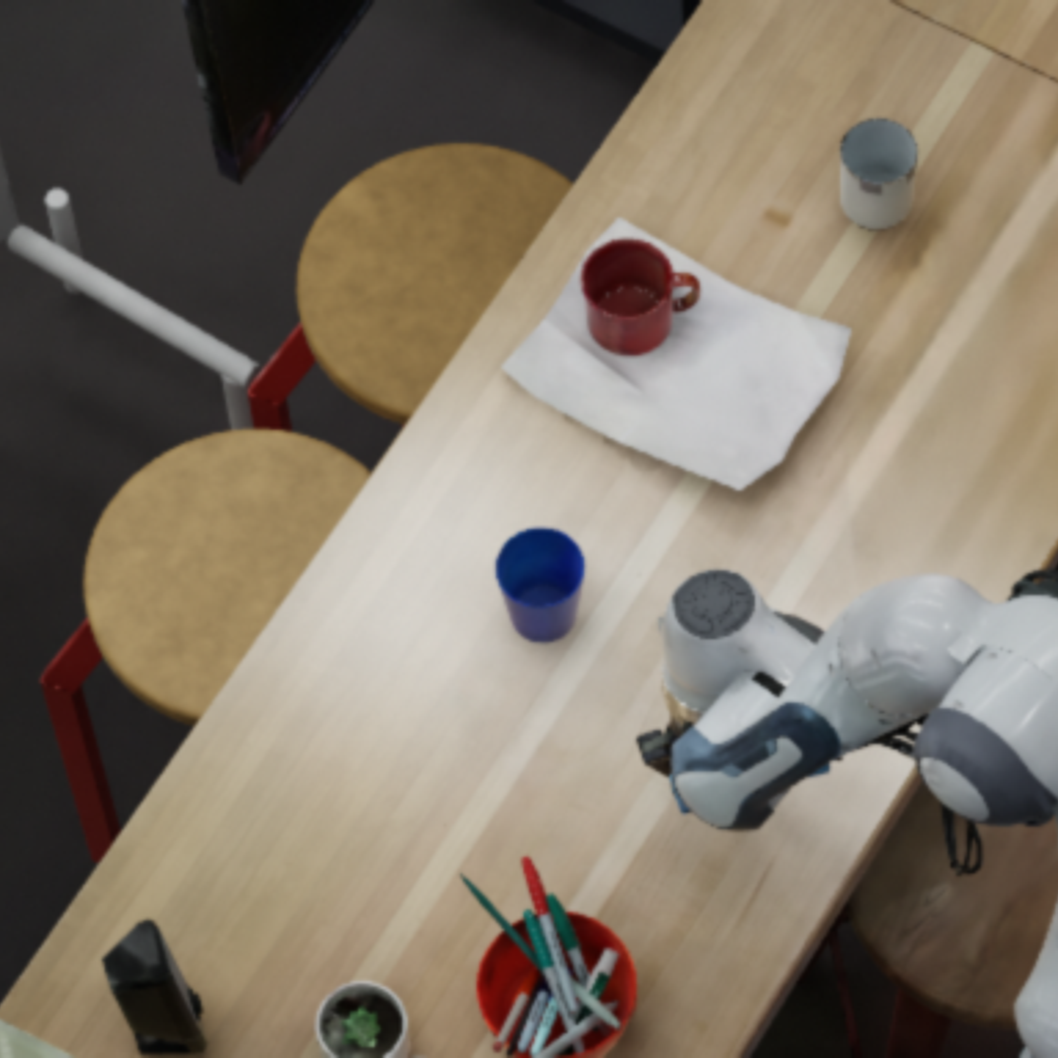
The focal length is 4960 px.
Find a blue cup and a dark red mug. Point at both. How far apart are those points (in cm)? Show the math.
Blue cup: pixel (530, 568), depth ≈ 456.8 cm
Dark red mug: pixel (624, 287), depth ≈ 473.0 cm
Difference across the image ≈ 28.1 cm
Depth difference = 473.0 − 456.8 = 16.2 cm
Total distance = √(difference across the image² + depth difference²) = √(28.1² + 16.2²) = 32.4 cm
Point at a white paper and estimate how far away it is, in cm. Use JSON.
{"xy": [728, 400], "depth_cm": 466.2}
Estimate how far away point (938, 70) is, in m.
4.84
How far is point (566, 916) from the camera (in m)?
4.35
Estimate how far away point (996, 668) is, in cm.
381.9
